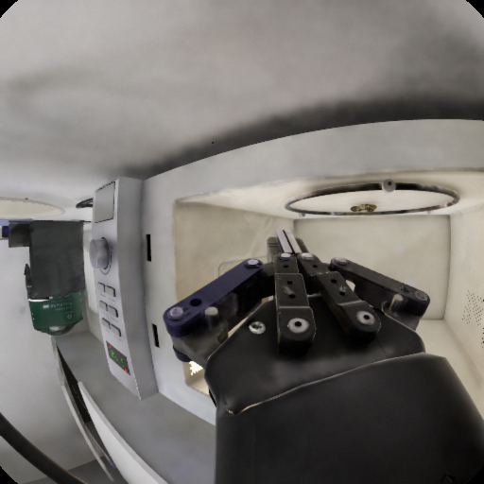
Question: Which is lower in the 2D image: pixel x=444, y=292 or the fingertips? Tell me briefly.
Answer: In the 2D image, pixel x=444, y=292 appears lower than the fingertips.

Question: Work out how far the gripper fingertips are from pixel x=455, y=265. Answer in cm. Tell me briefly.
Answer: approx 29.5 centimeters

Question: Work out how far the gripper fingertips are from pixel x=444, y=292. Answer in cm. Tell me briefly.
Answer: approx 32.2 centimeters

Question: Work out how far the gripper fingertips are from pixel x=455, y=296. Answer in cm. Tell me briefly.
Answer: approx 29.4 centimeters

